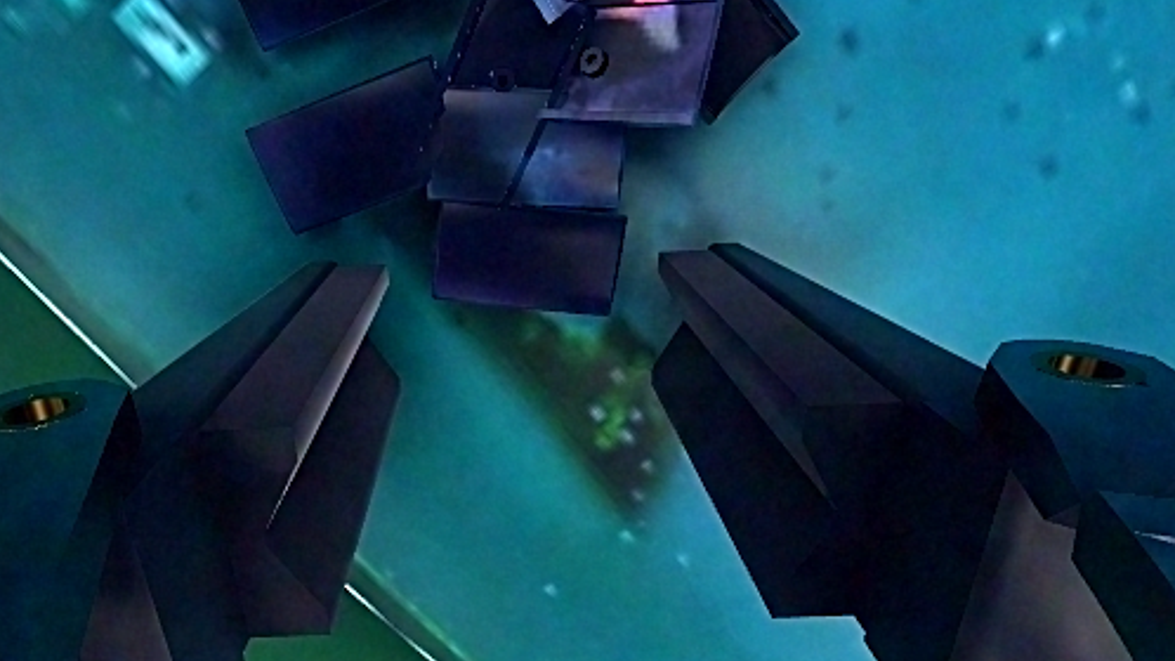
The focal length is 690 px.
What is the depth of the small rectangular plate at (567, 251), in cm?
10.4
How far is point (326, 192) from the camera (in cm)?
9.7
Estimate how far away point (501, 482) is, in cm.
12.2
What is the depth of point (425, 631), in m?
0.136
